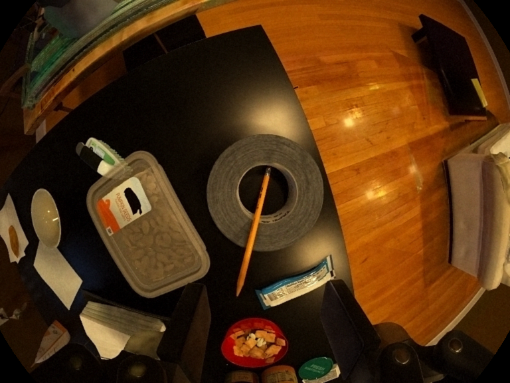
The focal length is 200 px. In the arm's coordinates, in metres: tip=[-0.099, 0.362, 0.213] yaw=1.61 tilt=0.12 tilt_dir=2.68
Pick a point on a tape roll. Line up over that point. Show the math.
Tape roll: pixel (232, 209)
Spot straight below the gripper: (249, 208)
Gap right in the picture: about -0.024 m
Gap up in the picture: about 0.007 m
Picture right, in the arm's axes = (cos(yaw), sin(yaw)) = (cos(1.61), sin(1.61)) = (-0.039, 0.999)
Picture up, in the arm's axes = (-sin(yaw), cos(yaw)) = (-0.999, -0.039)
Move = gap right * picture right + gap up * picture up = -0.024 * (-0.039, 0.999) + 0.007 * (-0.999, -0.039) = (-0.006, -0.024) m
New position = tip + move = (-0.099, 0.362) + (-0.006, -0.024) = (-0.105, 0.338) m
Length of the move = sqrt((-0.006)^2 + (-0.024)^2) = 0.025 m
Lined up to begin with (within 0.02 m)? 0.025 >= 0.02, so no
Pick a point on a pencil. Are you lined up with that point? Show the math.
Pencil: pixel (254, 227)
Spot straight below the gripper: (249, 208)
Gap right in the picture: about 0.004 m
Gap up in the picture: about -0.014 m
Picture right, in the arm's axes = (cos(yaw), sin(yaw)) = (cos(1.61), sin(1.61)) = (-0.039, 0.999)
Picture up, in the arm's axes = (-sin(yaw), cos(yaw)) = (-0.999, -0.039)
Move = gap right * picture right + gap up * picture up = 0.004 * (-0.039, 0.999) + (-0.014) * (-0.999, -0.039) = (0.014, 0.005) m
New position = tip + move = (-0.099, 0.362) + (0.014, 0.005) = (-0.085, 0.367) m
Length of the move = sqrt(0.014^2 + 0.005^2) = 0.015 m
Lined up (within 0.02 m)? 0.015 < 0.02, so yes
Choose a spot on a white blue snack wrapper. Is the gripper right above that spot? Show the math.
White blue snack wrapper: pixel (311, 278)
Spot straight below the gripper: (249, 208)
Gap right in the picture: about 0.101 m
Gap up in the picture: about -0.119 m
Picture right, in the arm's axes = (cos(yaw), sin(yaw)) = (cos(1.61), sin(1.61)) = (-0.039, 0.999)
Picture up, in the arm's axes = (-sin(yaw), cos(yaw)) = (-0.999, -0.039)
Move = gap right * picture right + gap up * picture up = 0.101 * (-0.039, 0.999) + (-0.119) * (-0.999, -0.039) = (0.115, 0.106) m
New position = tip + move = (-0.099, 0.362) + (0.115, 0.106) = (0.016, 0.468) m
Length of the move = sqrt(0.115^2 + 0.106^2) = 0.156 m
Lined up (within 0.02 m)? 0.156 >= 0.02, so no
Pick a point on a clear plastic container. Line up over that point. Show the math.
Clear plastic container: pixel (165, 255)
Spot straight below the gripper: (249, 208)
Gap right in the picture: about -0.115 m
Gap up in the picture: about -0.053 m
Picture right, in the arm's axes = (cos(yaw), sin(yaw)) = (cos(1.61), sin(1.61)) = (-0.039, 0.999)
Picture up, in the arm's axes = (-sin(yaw), cos(yaw)) = (-0.999, -0.039)
Move = gap right * picture right + gap up * picture up = -0.115 * (-0.039, 0.999) + (-0.053) * (-0.999, -0.039) = (0.057, -0.113) m
New position = tip + move = (-0.099, 0.362) + (0.057, -0.113) = (-0.042, 0.249) m
Length of the move = sqrt(0.057^2 + (-0.113)^2) = 0.127 m
Lined up to begin with (within 0.02 m)? 0.127 >= 0.02, so no
